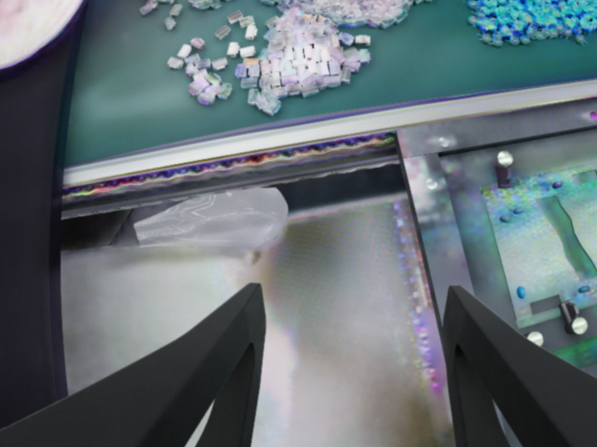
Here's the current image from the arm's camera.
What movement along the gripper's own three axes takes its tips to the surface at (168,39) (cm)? 12.6 cm to the left, then 3.1 cm up, then 21.3 cm forward
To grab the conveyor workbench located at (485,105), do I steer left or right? right
